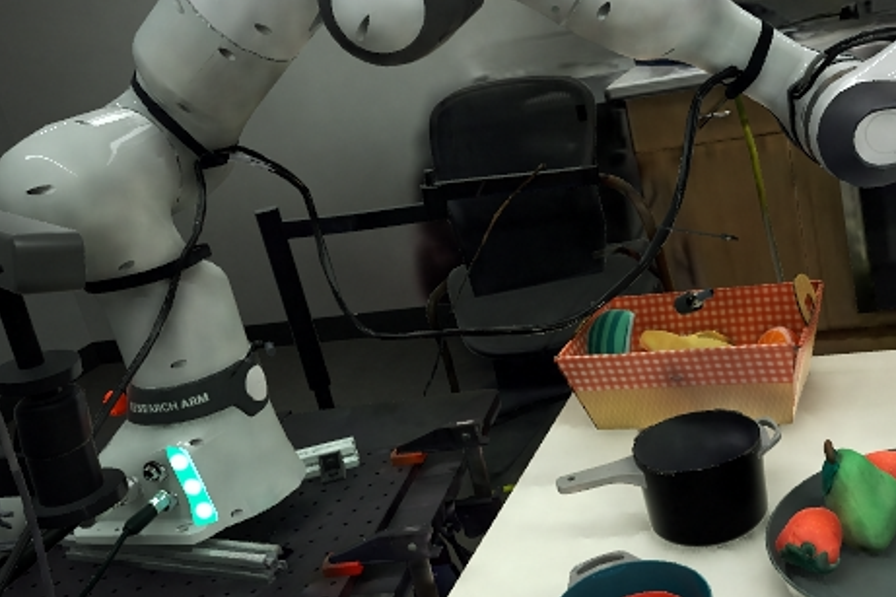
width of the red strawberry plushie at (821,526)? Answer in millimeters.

About 44 millimeters, judging by the image.

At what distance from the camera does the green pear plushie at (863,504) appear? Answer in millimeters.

About 862 millimeters from the camera.

